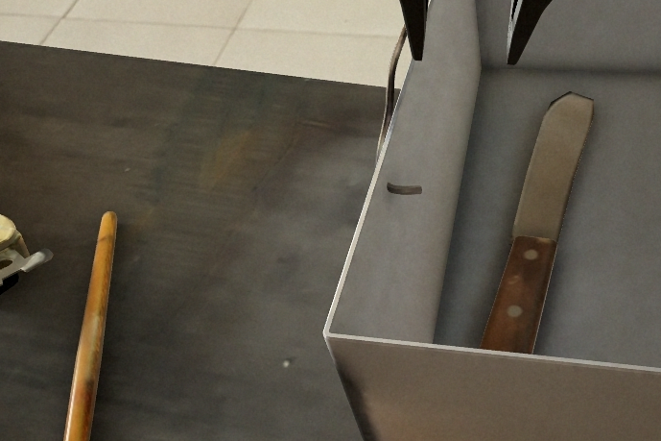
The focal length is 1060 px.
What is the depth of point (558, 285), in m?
0.485
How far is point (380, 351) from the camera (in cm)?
32.7
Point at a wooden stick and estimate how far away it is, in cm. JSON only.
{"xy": [84, 385], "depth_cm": 45.8}
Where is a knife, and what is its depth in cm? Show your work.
Pixel: (564, 153)
Endpoints: (515, 217), (561, 229)
Size in pixels = √((561 - 515)² + (229 - 217)²) = 48 px
Real size ≈ 2.3 cm
Depth = focal length × real size / size in pixels = 1060 × 2.3 / 48 = 50.8 cm
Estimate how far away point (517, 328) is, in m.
0.454
